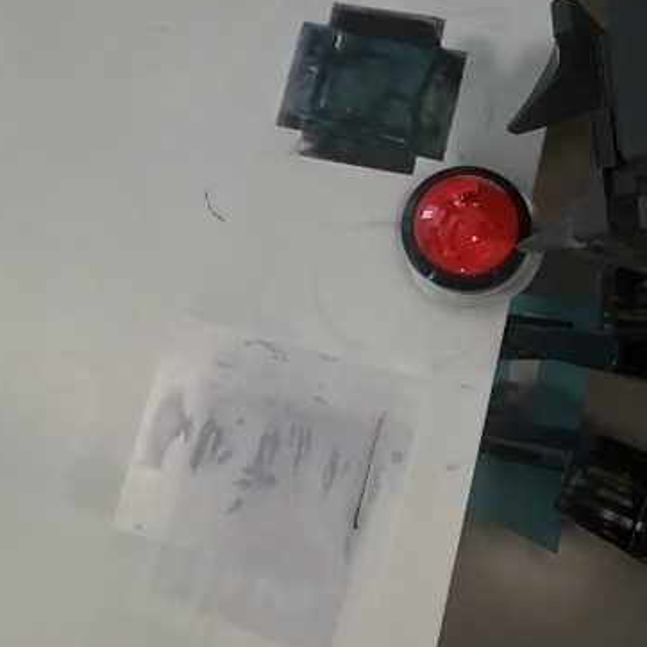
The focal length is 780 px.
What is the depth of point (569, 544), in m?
1.252
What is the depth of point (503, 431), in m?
1.114
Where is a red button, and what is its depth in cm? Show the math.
Position in the image: (447, 231)
Opposite edges: (471, 166), (471, 309)
Span in pixels = 309 - 166 = 143 px
Physical span ~ 11.4 cm
Distance from the camera = focal length * physical span / span in pixels = 780 * 11.4 / 143 = 62.2 cm
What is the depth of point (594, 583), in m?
1.233
